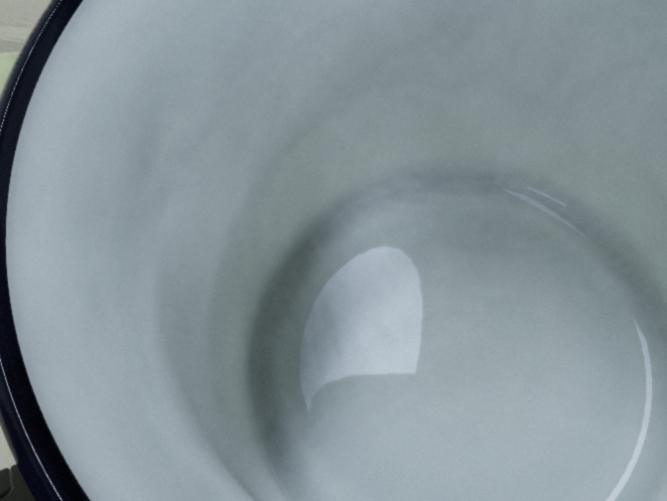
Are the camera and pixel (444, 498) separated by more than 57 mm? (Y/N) Y
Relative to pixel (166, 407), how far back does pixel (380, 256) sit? That's about 72 mm.
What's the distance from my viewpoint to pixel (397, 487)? Roughly 117 mm.
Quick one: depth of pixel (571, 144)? Estimated at 119 mm.
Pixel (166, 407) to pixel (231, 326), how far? Roughly 50 mm in a straight line.
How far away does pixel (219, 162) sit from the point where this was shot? Approximately 95 mm.
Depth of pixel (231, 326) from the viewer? Close to 115 mm.
